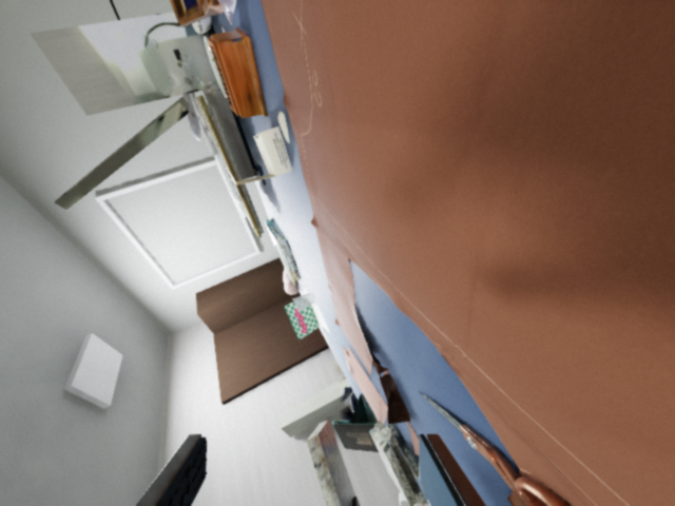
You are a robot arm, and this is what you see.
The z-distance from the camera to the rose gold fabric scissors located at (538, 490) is 9 inches.
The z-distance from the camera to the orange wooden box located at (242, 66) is 18 inches.
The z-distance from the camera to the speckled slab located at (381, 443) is 25 inches.
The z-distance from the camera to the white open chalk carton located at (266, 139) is 19 inches.
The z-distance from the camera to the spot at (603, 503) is 7 inches.
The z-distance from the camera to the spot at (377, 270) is 14 inches.
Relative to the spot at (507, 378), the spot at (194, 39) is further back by 20 inches.
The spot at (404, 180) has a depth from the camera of 9 inches.
